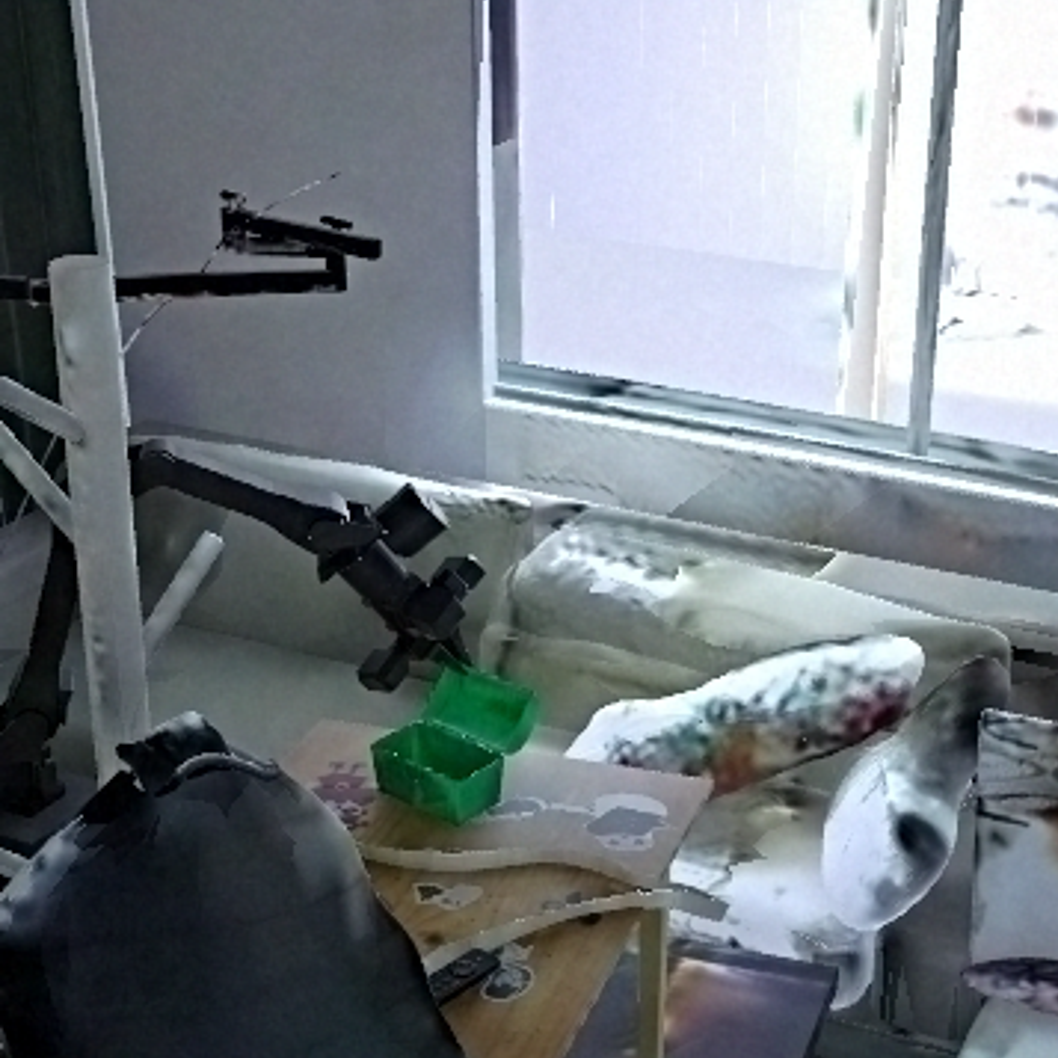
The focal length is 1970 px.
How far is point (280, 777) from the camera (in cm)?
138.8
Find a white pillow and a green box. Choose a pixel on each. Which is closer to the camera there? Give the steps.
White pillow: at (866, 834), depth: about 289.3 cm
Green box: at (478, 703), depth: about 228.6 cm
Compare the depths: 228.6 < 289.3
Closer to the camera: green box
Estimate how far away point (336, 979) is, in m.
1.433
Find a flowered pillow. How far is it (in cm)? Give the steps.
Position in the image: (831, 694)
Opposite edges: (733, 670), (769, 778)
Apparent size = sqrt((769 - 733)^2 + (778 - 670)^2) = 114 px
True size: about 19.5 cm
Distance = focal length * true size / apparent size = 1970 * 19.5 / 114 = 337.0 cm
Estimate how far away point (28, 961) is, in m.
1.337
